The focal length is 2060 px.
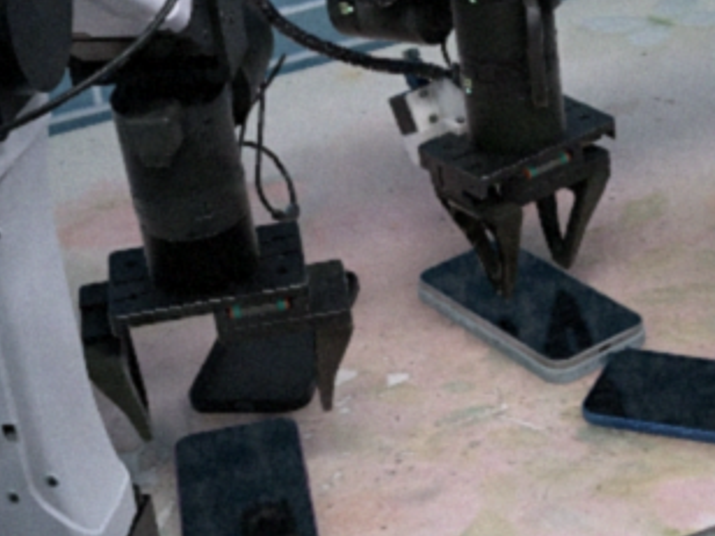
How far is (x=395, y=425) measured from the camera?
3.868 feet

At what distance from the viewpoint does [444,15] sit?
1.176m

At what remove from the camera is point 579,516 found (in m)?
1.079

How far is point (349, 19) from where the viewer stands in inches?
46.68

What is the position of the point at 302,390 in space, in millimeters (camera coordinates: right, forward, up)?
(-32, 1200, -71)

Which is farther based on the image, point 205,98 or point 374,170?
point 374,170

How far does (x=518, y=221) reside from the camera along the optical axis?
1182 mm

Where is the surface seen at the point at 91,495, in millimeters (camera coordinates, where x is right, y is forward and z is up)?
(-104, 815, -89)

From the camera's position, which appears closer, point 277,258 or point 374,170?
point 277,258

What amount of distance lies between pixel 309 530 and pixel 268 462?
0.231ft

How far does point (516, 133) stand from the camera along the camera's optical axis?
3.830ft

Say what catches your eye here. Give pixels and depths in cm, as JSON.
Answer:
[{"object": "black phone", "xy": [537, 326], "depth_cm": 122.1}]

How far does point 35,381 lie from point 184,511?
348 millimetres

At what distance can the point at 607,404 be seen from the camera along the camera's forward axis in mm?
1149

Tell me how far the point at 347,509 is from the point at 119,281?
175mm

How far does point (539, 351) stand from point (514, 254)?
2.32 inches

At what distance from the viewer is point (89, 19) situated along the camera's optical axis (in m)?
0.914
